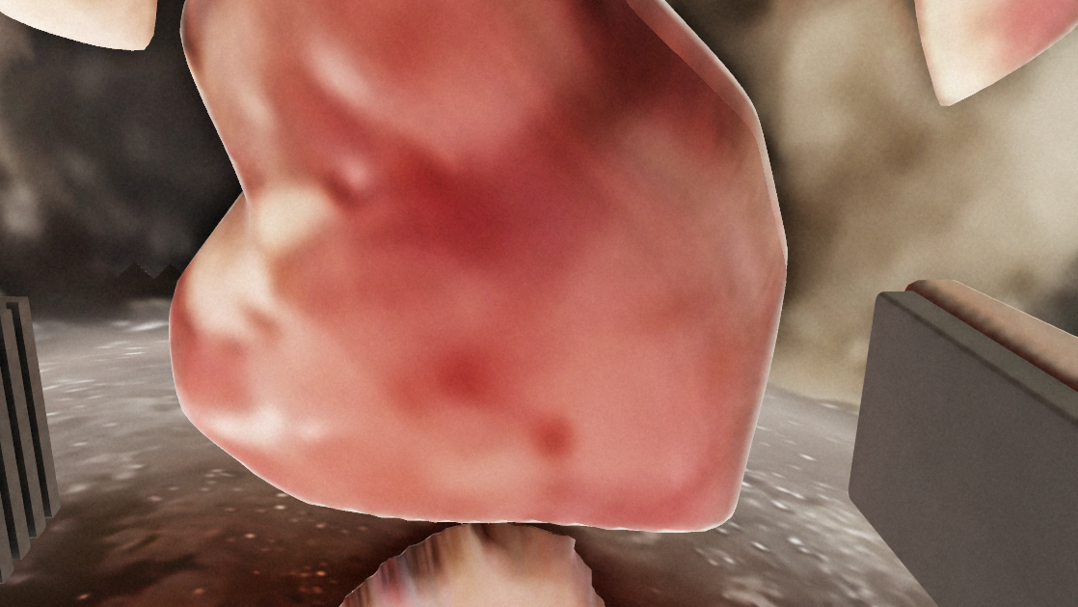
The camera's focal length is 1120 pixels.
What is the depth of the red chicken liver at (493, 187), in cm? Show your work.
Real size ≈ 5.4 cm
Edges: (238, 178), (778, 199)
Size in the image = √((778 - 238)² + (199 - 178)²) = 540 px
Depth = focal length × real size / size in the image = 1120 × 5.4 / 540 = 11.2 cm
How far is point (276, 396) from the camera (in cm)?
11.9
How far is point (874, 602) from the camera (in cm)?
26.0
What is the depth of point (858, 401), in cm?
14.2
